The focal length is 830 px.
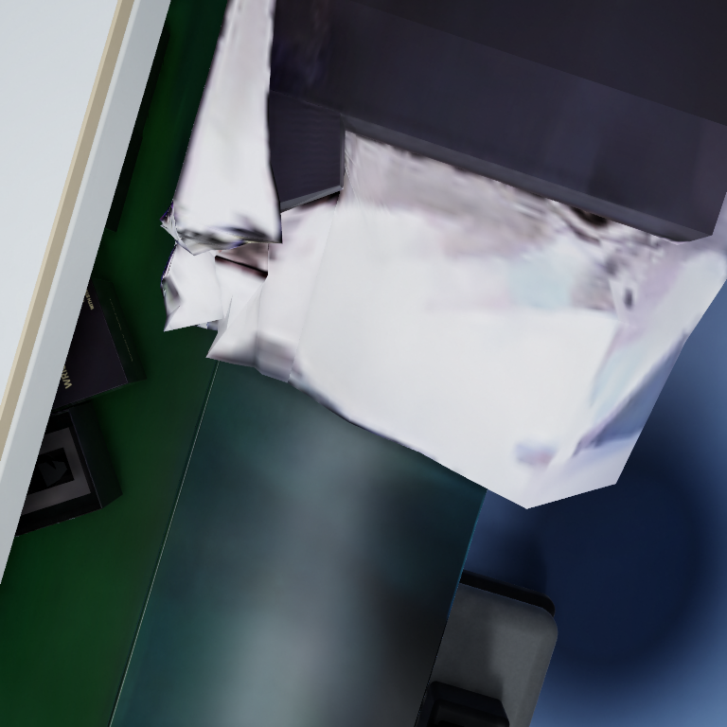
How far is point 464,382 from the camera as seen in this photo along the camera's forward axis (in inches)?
29.55

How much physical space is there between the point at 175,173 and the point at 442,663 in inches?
39.10

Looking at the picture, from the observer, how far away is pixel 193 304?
69.8 centimetres

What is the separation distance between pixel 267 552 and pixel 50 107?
538 mm

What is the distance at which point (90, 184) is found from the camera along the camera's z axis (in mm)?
358

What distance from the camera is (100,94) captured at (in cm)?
34.5

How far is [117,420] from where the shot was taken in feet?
2.591

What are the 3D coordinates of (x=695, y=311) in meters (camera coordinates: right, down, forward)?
(0.310, -0.048, 0.777)

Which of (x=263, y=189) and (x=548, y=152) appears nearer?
(x=263, y=189)

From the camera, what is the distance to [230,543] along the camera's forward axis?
79.4 centimetres

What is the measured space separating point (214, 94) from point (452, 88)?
199 mm

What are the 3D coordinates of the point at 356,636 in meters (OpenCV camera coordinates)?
(-0.007, 0.262, 0.798)

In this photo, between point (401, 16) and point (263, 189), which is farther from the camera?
point (401, 16)

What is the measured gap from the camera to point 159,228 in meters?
0.784

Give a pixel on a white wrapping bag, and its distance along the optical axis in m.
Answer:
(564, 297), 0.729 m

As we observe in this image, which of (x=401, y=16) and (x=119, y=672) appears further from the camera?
(x=119, y=672)

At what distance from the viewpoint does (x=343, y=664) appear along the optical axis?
2.620 ft
